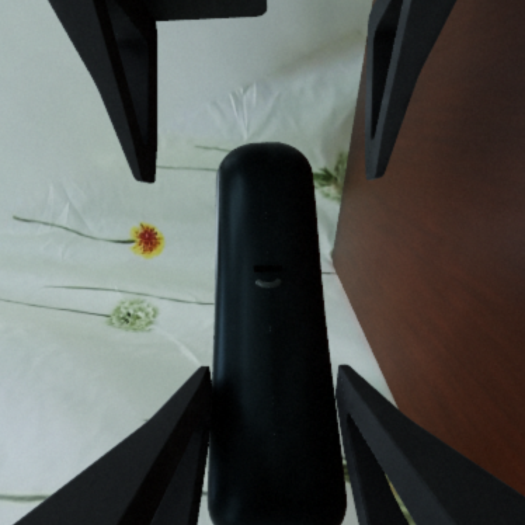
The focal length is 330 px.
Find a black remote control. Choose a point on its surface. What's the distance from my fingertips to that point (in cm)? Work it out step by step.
Where the fingertips would meet: at (274, 381), depth ≈ 10.8 cm
Black remote control: at (273, 421), depth ≈ 9.8 cm
Ahead = object depth - fingertip depth = 9.8 - 10.8 = -1.0 cm
Right of the fingertips ≈ -0.1 cm
Down from the fingertips ≈ 1.0 cm
Distance = sqrt(ahead^2 + right^2 + down^2) = sqrt((-1.0)^2 + (-0.1)^2 + 1.0^2) = 1.4 cm
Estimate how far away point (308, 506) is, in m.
0.089
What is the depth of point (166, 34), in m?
0.487
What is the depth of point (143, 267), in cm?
56.4
